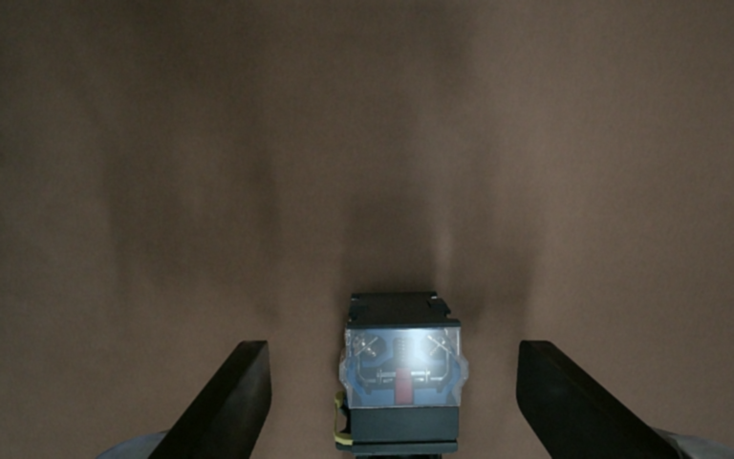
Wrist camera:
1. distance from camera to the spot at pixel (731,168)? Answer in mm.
About 98 mm from the camera.
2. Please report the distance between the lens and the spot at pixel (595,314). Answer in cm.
Around 10.7 cm.
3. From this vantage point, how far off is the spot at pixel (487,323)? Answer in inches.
Approximately 4.2 in.
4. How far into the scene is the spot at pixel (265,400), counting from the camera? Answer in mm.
About 75 mm from the camera.
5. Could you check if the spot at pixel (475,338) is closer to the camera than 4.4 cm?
No.
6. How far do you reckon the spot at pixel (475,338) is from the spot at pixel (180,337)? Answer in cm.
Somewhere around 11.6 cm.
